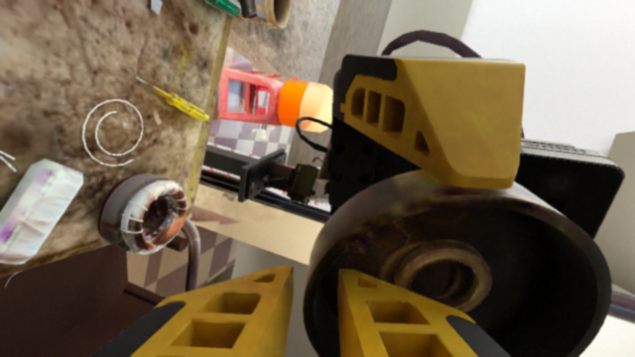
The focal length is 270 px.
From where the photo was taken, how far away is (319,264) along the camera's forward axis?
0.072 metres

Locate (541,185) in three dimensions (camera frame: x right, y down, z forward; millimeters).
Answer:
(105, 3, 128)

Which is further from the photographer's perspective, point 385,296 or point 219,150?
point 219,150

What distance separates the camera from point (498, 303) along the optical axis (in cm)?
9.3

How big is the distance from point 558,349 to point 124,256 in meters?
1.003

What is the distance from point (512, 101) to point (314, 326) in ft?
0.267

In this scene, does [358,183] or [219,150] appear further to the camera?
[219,150]

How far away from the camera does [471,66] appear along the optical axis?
7.2cm

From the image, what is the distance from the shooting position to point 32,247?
0.206 meters

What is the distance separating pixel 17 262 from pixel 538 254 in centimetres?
31.5

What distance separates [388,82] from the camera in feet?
0.263

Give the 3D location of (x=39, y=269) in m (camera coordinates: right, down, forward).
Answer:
(-0.616, 0.201, 0.604)

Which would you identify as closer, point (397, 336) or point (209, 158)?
point (397, 336)

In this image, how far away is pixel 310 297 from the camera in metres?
0.077

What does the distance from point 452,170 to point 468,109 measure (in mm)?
17

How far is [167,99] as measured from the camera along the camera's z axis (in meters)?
0.321

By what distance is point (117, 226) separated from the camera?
0.902 ft
